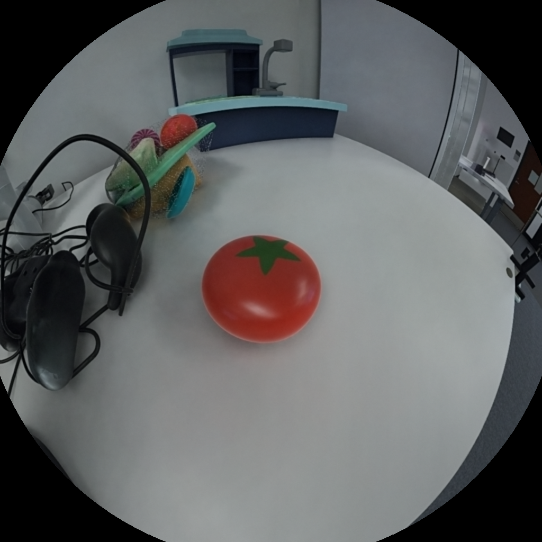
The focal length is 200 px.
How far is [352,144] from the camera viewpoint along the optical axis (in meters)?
0.425

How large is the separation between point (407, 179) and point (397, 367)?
359 mm

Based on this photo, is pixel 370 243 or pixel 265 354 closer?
pixel 265 354

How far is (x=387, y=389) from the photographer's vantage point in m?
0.089

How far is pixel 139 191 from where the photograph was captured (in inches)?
4.77

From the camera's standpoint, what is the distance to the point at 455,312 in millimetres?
119

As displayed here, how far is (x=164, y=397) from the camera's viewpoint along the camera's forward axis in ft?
0.281

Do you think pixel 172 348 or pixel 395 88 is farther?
pixel 395 88

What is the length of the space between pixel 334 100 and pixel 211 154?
19.06 inches

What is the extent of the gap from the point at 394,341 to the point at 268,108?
0.437 meters

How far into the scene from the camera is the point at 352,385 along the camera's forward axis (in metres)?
0.094

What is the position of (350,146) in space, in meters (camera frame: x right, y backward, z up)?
(0.198, -0.405, 0.310)

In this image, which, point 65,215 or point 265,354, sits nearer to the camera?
point 265,354

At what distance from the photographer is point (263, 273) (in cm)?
8.3

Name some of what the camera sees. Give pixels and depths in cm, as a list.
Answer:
- red toy tomato [278,300]: 7.7 cm

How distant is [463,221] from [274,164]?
340 millimetres

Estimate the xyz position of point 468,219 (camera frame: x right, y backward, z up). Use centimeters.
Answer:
(36.1, -22.9, 9.3)

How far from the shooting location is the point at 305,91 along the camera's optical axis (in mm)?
520
